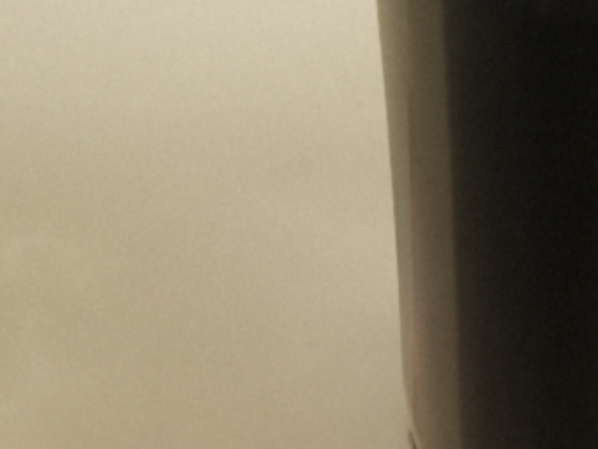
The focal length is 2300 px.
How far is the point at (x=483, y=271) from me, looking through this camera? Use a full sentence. The camera depth at the point at (x=483, y=271) is 28.6 inches.
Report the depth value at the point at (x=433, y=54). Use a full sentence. The z-distance from the camera to the point at (x=433, y=54) is 28.2 inches.
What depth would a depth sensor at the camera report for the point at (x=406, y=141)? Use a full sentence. The point at (x=406, y=141) sits 30.6 inches from the camera.
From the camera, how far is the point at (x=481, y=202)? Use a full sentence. The point at (x=481, y=202) is at a depth of 28.1 inches.
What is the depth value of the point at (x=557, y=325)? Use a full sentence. Seen from the camera, the point at (x=557, y=325) lies at a depth of 28.4 inches.
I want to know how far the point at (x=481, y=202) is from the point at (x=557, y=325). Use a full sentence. The point at (x=481, y=202) and the point at (x=557, y=325) sit about 1.8 inches from each other.
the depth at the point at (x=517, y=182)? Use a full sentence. The camera is separated from the point at (x=517, y=182) by 27.5 inches.
